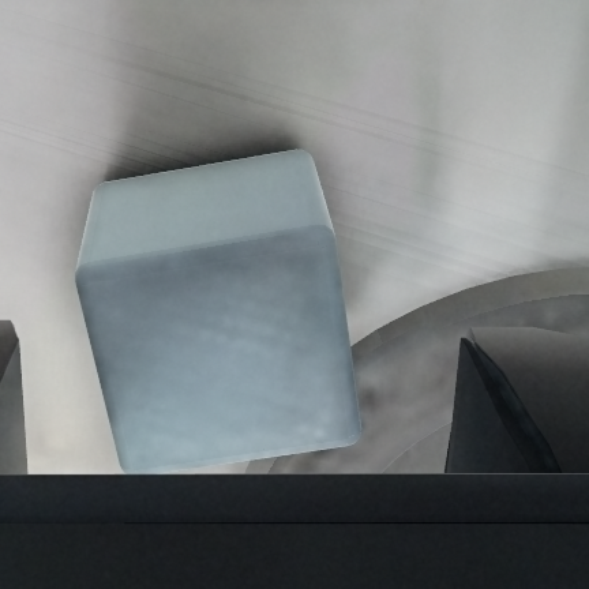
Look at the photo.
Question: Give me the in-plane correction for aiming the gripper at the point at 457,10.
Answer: right 24 mm, up 31 mm

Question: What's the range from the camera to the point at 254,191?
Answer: 114 mm

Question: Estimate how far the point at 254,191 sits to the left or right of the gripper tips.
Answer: right 3 mm

